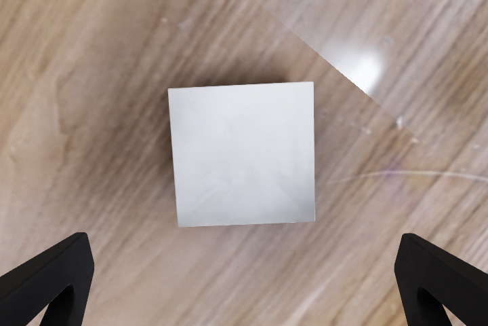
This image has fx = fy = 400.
1. how far from the small white box at pixel x=218, y=172 are the gripper tips right now
From the fingertips, the distance to the small white box at pixel x=218, y=172 comes to 0.042 meters.
2. Along the gripper frame's vertical axis, how far is the surface at x=124, y=2 from where the gripper points?
In the end effector frame, the vertical misalignment between the approach axis and the surface at x=124, y=2 is 0.050 meters up.
3. distance left right from fingers to the surface at x=102, y=185?
The side-to-side move that centers the gripper on the surface at x=102, y=185 is 0.071 meters left.
